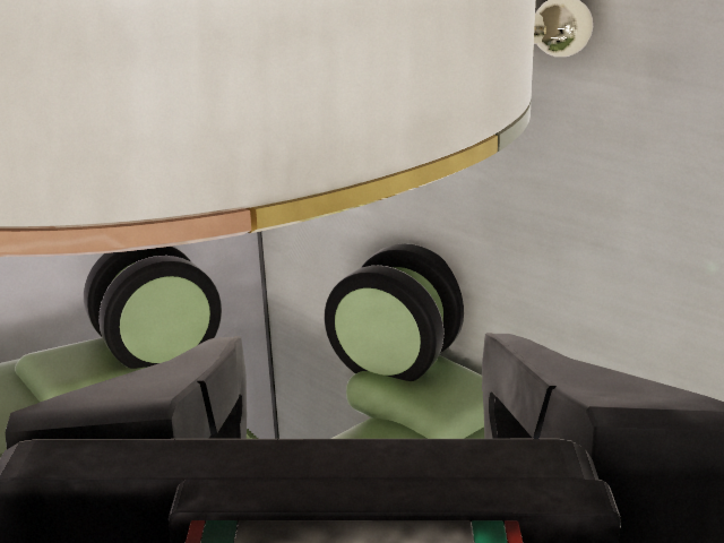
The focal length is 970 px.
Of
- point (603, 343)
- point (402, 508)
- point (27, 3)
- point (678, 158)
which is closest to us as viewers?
point (402, 508)

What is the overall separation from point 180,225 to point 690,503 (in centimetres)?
13.8

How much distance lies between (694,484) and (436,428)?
0.297m

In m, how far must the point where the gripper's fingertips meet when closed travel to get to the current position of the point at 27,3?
0.102

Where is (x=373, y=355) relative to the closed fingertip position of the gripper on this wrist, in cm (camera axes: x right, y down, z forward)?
(0.2, 2.0, 25.2)

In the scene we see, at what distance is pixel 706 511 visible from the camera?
0.387 feet

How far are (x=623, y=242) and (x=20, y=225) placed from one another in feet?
0.780

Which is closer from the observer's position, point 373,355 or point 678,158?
point 678,158

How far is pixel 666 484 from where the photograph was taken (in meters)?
0.117

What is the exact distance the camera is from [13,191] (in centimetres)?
21.4

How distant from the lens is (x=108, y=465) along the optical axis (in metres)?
0.107

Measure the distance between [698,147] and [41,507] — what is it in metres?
0.288

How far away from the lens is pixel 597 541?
0.101 meters

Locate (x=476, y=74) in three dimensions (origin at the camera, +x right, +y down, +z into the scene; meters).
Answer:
(0.031, -0.053, 0.261)

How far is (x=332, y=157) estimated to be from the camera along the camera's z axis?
0.233 meters

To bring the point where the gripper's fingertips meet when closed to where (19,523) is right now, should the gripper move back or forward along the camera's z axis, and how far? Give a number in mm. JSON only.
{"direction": "back", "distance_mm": 85}

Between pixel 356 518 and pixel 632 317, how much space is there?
0.991 ft

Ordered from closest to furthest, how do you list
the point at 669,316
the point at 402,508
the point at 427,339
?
1. the point at 402,508
2. the point at 669,316
3. the point at 427,339

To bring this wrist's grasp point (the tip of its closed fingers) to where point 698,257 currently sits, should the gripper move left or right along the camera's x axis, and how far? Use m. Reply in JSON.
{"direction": "right", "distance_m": 0.119}

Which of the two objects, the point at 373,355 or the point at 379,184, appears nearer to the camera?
the point at 379,184

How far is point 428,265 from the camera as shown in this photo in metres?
0.447

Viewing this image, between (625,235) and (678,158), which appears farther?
(625,235)

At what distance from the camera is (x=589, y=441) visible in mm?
116

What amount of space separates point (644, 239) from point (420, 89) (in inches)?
6.18

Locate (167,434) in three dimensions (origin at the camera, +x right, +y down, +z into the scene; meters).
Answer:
(-0.023, 0.019, 0.116)

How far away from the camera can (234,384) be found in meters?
0.167

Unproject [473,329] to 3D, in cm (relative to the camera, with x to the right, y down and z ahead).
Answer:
(5.2, 2.7, 45.3)
